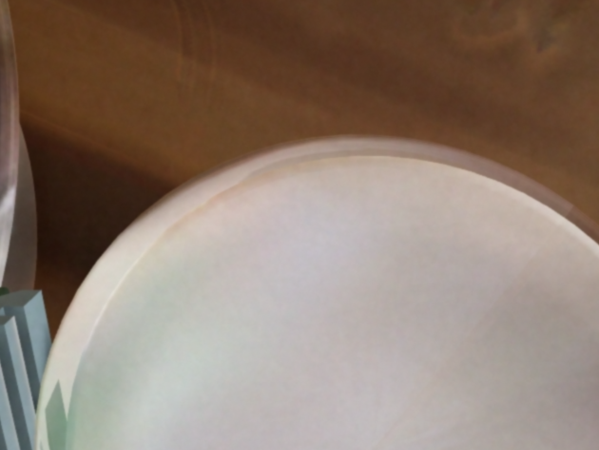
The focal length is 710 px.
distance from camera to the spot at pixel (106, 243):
270 millimeters
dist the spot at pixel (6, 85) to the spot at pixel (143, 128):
124 millimeters
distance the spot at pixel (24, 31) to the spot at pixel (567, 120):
209 millimeters
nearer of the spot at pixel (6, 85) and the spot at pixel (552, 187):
the spot at pixel (6, 85)
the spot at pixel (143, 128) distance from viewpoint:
278 millimeters
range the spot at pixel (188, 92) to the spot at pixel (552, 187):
141 millimeters
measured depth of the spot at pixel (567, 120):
262 millimeters
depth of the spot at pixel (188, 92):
279 millimeters
